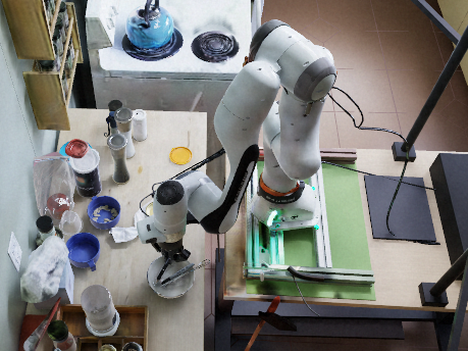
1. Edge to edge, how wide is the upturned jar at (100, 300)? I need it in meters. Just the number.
0.08
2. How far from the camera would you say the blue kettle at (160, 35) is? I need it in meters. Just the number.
2.17
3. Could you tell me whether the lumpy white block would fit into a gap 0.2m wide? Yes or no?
Yes.
